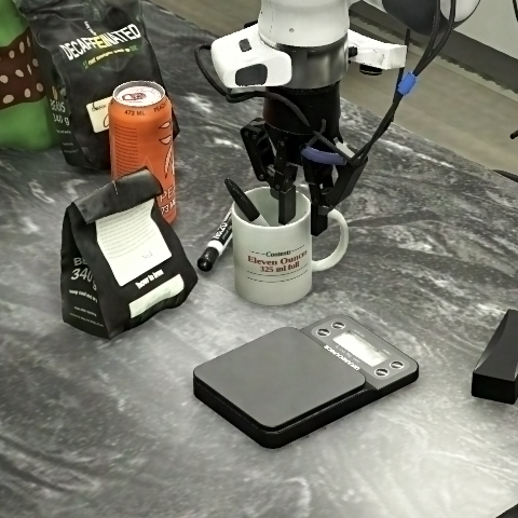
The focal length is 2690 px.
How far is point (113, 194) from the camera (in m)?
2.68
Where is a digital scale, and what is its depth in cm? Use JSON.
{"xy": [298, 383], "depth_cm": 258.6}
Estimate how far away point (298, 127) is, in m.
2.61
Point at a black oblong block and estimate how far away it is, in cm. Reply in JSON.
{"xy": [493, 384], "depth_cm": 259.9}
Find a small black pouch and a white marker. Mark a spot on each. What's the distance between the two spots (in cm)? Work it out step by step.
Small black pouch: pixel (101, 255), depth ≈ 268.3 cm
White marker: pixel (226, 236), depth ≈ 283.5 cm
Difference in the image plane ≈ 11.9 cm
Depth difference = 283.5 - 268.3 = 15.2 cm
Distance = √(difference in the image plane² + depth difference²) = √(11.9² + 15.2²) = 19.3 cm
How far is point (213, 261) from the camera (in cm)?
280.0
